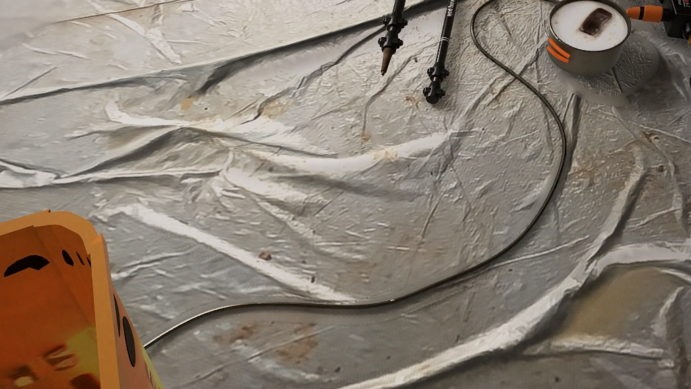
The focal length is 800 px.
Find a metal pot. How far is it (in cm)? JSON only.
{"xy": [572, 48], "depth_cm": 124.2}
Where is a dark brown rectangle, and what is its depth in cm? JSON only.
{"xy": [594, 20], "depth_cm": 127.3}
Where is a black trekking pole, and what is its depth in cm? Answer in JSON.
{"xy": [388, 41], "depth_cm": 115.4}
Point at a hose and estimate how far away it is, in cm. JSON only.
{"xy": [420, 291], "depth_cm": 110.0}
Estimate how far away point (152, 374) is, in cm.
87.3
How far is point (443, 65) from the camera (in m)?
1.30
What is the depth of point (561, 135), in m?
1.23
